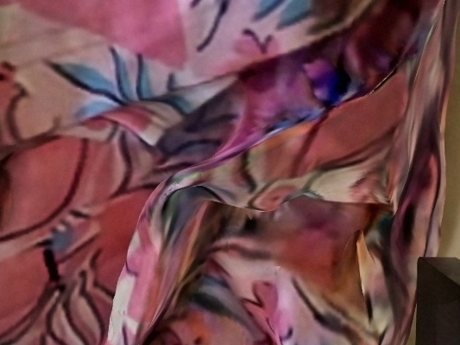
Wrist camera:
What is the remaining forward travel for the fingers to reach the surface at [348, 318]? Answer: 1.9 centimeters.
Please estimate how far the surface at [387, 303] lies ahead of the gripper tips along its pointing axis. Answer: 2.3 centimeters.
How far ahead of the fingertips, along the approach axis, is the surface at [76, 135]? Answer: 2.8 centimeters.
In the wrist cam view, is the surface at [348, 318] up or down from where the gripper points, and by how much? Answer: Down: 1.3 centimeters.
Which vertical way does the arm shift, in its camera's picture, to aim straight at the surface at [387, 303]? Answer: Down.
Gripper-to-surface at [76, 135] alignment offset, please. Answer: Left: 3.6 centimeters, up: 3.4 centimeters.
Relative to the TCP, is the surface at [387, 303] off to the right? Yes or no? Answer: Yes.
